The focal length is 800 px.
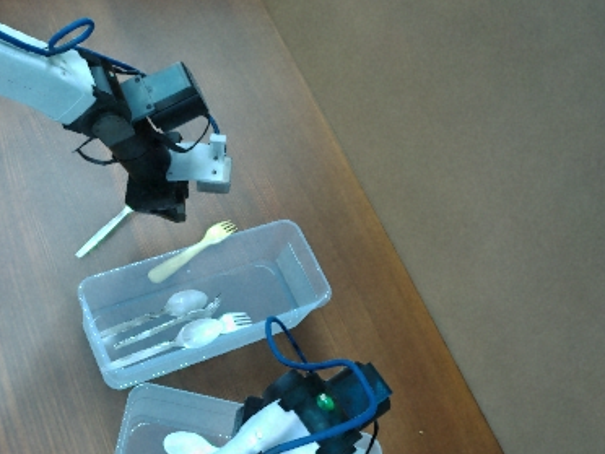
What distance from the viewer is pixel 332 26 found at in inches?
49.24

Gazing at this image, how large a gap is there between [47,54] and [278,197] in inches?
21.00

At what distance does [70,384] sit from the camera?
39.22 inches

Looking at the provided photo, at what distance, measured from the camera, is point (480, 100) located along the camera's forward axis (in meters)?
1.003

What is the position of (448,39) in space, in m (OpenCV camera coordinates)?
(0.181, -0.233, 1.027)

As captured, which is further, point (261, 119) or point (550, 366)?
point (261, 119)

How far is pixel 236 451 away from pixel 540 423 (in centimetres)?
60.1

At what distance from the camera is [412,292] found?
122.6 cm

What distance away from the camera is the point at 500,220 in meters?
1.026

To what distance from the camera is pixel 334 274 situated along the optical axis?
119.9 centimetres

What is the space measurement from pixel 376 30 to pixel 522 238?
14.55 inches

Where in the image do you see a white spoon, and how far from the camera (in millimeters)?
(176,305), 1081 millimeters

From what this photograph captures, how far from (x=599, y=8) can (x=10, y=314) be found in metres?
0.772

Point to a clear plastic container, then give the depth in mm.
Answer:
[282, 290], 1155 mm

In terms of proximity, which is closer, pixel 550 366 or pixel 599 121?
pixel 599 121

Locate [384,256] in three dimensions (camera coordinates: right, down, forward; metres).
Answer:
(0.126, 0.046, 1.243)

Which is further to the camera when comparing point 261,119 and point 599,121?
point 261,119

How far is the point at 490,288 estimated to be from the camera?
1.077 meters

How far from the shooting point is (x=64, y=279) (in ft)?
3.487
